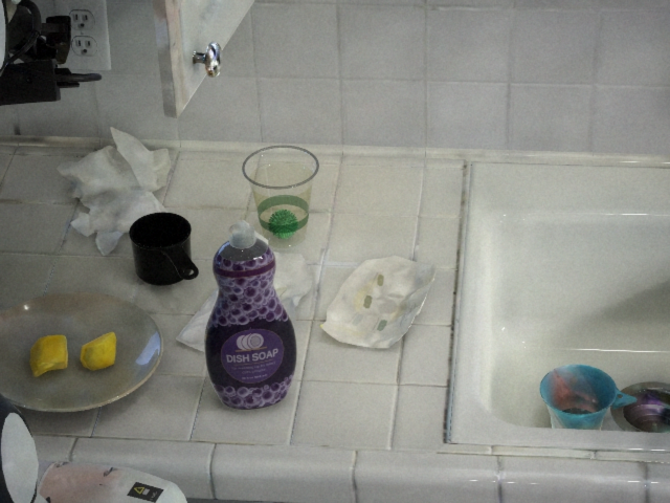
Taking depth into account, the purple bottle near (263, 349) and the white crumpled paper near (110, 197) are 47 cm apart.
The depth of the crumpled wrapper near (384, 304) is 227 cm.
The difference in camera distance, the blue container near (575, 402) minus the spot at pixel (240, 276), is 39 cm.
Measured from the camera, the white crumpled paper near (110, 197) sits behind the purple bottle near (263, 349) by 37 cm.
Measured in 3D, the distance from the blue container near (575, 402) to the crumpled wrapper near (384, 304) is 31 cm.
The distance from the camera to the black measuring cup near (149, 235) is 235 cm.
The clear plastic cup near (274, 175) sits 238 cm from the camera.
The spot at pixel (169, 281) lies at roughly 231 cm from the camera.
